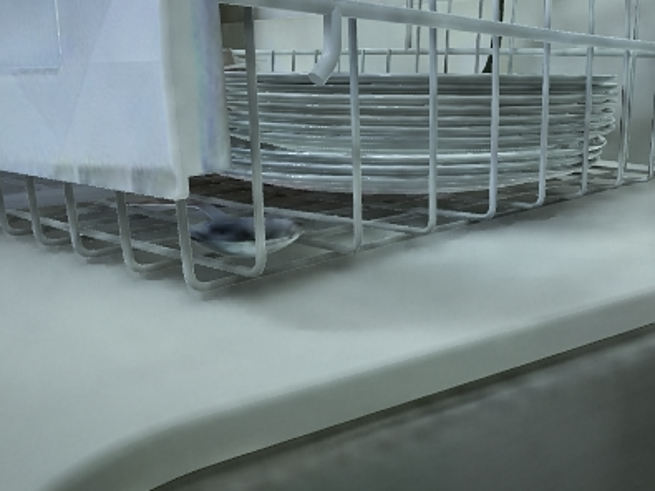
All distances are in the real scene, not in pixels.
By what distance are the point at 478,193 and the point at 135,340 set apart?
29.4 cm

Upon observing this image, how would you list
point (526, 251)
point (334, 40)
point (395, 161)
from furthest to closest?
point (395, 161), point (526, 251), point (334, 40)

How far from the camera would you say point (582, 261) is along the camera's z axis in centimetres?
30.0

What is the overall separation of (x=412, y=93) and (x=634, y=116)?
12.23 inches

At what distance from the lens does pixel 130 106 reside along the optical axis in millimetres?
226

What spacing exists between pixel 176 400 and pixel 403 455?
6.0cm

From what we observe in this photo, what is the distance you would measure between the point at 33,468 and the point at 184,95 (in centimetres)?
10.2

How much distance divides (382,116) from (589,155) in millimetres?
128

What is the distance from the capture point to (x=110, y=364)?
0.695 ft

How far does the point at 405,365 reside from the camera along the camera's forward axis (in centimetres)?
20.7

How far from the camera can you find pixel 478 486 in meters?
0.220

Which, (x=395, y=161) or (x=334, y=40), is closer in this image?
(x=334, y=40)

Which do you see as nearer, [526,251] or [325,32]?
[325,32]

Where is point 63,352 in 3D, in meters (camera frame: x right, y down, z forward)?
(-0.069, 0.028, 0.222)

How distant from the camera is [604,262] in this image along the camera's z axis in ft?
0.971

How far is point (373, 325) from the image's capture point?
232 mm

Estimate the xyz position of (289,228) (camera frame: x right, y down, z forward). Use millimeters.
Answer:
(-14, -7, 306)

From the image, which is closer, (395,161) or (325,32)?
(325,32)

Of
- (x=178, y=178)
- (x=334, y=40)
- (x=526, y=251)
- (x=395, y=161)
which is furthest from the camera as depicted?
(x=395, y=161)

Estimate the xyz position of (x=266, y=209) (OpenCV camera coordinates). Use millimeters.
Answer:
(-30, -19, 403)

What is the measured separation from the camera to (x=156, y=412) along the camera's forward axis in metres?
0.181

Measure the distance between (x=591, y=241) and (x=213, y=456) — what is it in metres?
0.215

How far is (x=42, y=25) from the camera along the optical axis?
261mm
